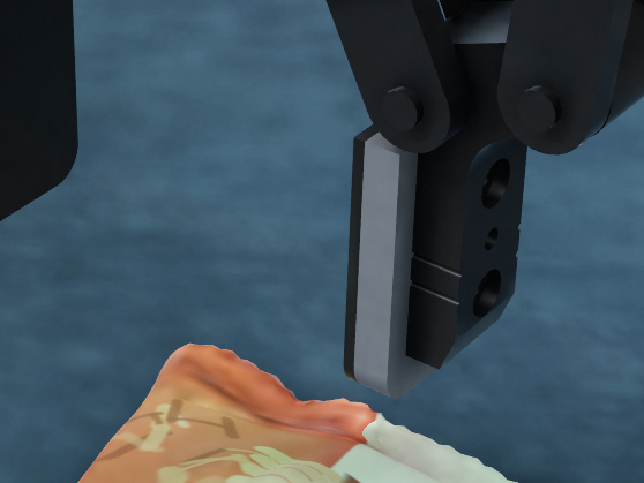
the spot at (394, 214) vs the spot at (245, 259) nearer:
The spot at (394, 214).
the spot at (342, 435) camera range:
42.5cm.
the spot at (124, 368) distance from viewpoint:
47.2cm.
